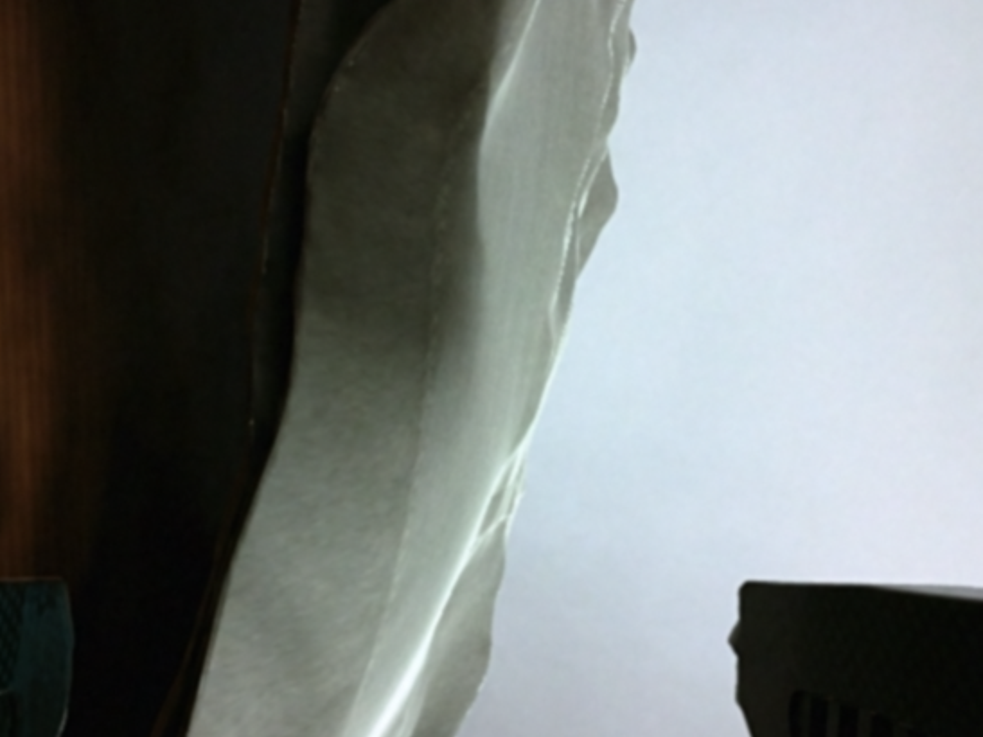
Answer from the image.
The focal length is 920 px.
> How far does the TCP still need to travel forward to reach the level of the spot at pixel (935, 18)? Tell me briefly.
31.5 centimeters more.
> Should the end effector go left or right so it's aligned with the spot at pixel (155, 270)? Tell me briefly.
The answer is left.
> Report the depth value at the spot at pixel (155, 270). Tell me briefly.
The spot at pixel (155, 270) sits about 15.1 centimeters away.
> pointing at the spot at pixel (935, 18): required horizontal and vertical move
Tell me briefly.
The offset is 22.5 centimeters right and 13.4 centimeters up.
